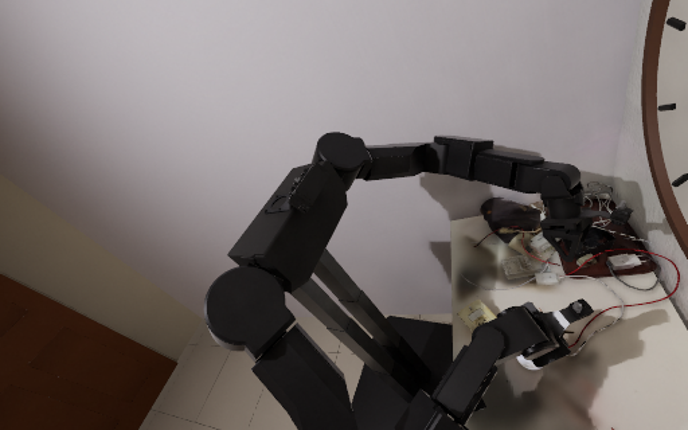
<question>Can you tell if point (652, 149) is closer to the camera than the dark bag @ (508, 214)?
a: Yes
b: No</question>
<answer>a: Yes</answer>
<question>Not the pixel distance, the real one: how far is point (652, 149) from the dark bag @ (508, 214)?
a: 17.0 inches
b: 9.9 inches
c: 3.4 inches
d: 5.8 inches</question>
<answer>a: 17.0 inches</answer>
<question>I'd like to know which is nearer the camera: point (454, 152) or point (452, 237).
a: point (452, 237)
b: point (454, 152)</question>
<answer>b: point (454, 152)</answer>
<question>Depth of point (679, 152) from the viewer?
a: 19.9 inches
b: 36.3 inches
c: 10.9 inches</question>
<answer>a: 19.9 inches</answer>
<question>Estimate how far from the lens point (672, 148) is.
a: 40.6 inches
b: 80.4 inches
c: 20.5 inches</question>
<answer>c: 20.5 inches</answer>
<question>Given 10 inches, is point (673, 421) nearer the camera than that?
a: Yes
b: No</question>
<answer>b: No</answer>
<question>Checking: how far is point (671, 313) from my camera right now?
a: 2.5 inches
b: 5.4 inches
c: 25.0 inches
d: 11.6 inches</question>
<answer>c: 25.0 inches</answer>
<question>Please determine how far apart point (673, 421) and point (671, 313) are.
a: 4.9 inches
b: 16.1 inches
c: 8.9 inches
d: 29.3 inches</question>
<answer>c: 8.9 inches</answer>
